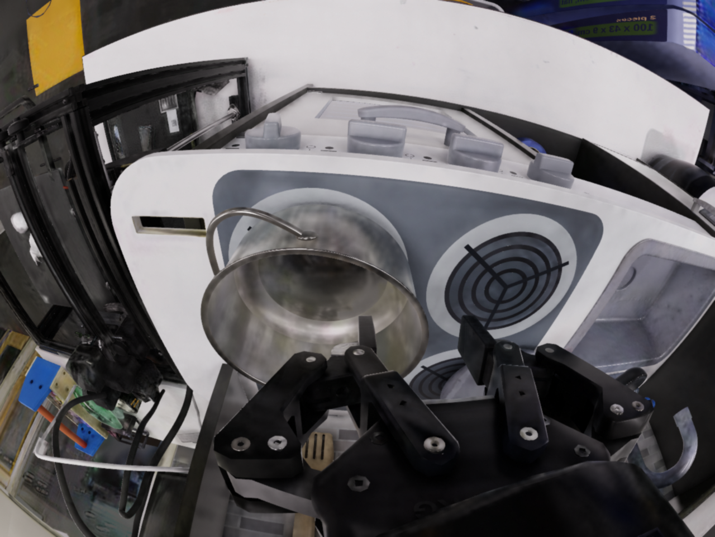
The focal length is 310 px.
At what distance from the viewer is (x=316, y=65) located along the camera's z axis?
54.2 centimetres

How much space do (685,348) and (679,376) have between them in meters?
0.041

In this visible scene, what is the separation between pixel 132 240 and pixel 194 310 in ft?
0.245

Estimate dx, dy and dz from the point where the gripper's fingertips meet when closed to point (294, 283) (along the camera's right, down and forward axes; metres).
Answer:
(-0.074, -0.024, 0.039)

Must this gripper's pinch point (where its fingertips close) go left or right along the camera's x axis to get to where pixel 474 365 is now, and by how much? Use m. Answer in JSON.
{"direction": "right", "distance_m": 0.023}

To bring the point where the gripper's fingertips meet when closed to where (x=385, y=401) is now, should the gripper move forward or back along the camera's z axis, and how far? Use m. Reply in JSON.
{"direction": "back", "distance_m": 0.085}

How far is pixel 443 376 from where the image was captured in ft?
0.905

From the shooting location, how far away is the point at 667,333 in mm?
282

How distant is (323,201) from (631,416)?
0.559ft

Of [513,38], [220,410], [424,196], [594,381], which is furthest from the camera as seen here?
[513,38]

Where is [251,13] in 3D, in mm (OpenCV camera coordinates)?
(-214, -515, 463)

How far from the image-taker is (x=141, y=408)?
487mm

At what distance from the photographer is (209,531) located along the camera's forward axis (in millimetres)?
178

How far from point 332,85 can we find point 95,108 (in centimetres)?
48.7

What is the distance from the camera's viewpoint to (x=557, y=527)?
2.4cm

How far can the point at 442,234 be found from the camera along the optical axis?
0.181m

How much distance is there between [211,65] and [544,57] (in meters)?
0.663

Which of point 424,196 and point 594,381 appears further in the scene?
point 424,196

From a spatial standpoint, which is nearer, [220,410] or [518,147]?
[220,410]

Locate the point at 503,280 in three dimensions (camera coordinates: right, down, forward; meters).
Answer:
(0.101, 0.008, 0.202)

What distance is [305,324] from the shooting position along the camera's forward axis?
0.753 ft

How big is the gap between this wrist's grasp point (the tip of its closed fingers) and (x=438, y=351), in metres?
0.098

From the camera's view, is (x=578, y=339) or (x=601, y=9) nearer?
(x=578, y=339)

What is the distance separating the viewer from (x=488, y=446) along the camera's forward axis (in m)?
0.070

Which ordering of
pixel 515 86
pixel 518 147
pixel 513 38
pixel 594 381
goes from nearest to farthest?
pixel 594 381 < pixel 518 147 < pixel 513 38 < pixel 515 86

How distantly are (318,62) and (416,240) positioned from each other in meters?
0.545

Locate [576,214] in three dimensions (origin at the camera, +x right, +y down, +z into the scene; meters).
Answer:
(0.142, -0.035, 0.167)
